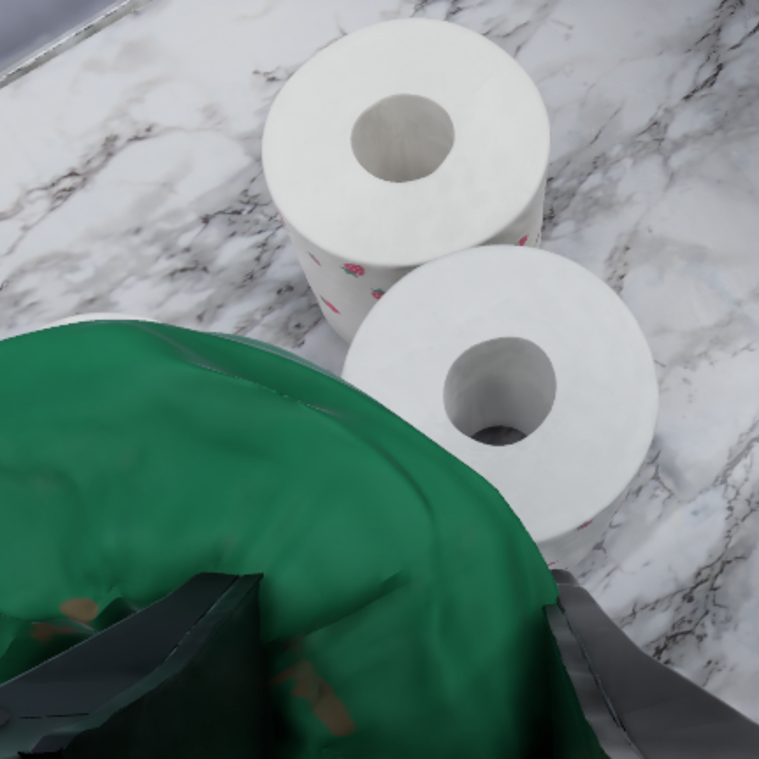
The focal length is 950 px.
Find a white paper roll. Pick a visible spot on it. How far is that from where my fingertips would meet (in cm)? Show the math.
Where the fingertips would meet: at (422, 570), depth ≈ 13.8 cm
White paper roll: at (394, 159), depth ≈ 41.8 cm
Forward = object depth - fingertip depth = 41.8 - 13.8 = 28.0 cm
Right of the fingertips ≈ -1.6 cm
Down from the fingertips ≈ -12.5 cm
Distance = √(forward² + right² + down²) = √(28.0² + (-1.6)² + (-12.5)²) = 30.7 cm
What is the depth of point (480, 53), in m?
0.380
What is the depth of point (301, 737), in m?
0.115
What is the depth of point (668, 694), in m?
0.092
